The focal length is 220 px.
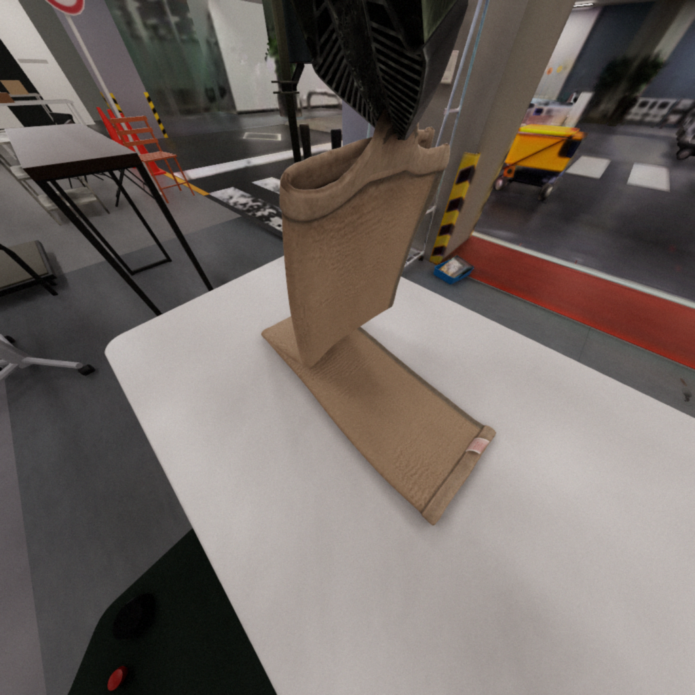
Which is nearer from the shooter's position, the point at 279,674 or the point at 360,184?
the point at 360,184

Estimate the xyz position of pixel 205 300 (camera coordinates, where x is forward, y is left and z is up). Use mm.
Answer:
(510, 332, 110)

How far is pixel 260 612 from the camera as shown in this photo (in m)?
0.22

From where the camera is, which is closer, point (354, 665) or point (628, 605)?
point (354, 665)

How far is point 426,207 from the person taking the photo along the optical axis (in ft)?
0.73

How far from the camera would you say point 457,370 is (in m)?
0.40

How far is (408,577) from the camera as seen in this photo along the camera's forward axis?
23.5cm

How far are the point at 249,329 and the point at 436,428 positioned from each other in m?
0.39

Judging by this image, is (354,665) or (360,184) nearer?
(360,184)

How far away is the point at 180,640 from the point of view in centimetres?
49.4

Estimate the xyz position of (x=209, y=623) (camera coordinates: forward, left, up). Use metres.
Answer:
(0.510, 0.322, -0.644)

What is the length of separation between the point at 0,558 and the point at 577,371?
1.89 metres

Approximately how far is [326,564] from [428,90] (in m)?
0.39

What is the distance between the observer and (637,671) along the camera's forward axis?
199mm

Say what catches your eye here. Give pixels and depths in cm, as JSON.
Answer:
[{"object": "long brown towel", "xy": [330, 194], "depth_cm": 12.9}, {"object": "rack", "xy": [467, 45], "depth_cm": 105.0}]

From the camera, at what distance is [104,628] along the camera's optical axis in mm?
503

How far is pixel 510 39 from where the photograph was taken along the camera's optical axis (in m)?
1.12

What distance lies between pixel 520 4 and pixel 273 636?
7.485 ft
